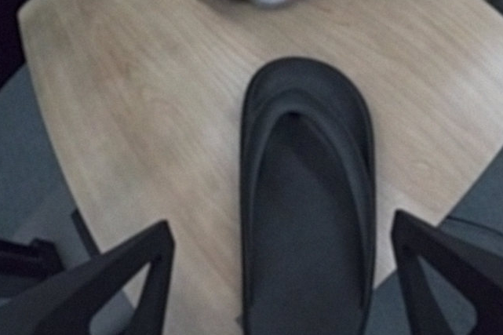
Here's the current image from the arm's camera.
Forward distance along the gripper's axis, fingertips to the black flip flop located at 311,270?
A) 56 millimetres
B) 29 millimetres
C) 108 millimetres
A
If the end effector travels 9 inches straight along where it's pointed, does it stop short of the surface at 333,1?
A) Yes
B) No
A
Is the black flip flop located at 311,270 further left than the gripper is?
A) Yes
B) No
B
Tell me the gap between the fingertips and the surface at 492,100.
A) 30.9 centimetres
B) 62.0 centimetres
A
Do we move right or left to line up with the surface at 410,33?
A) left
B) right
B
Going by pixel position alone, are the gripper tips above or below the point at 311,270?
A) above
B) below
A
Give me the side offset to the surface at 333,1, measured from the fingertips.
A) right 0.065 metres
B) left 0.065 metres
A
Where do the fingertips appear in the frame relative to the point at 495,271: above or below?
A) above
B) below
A
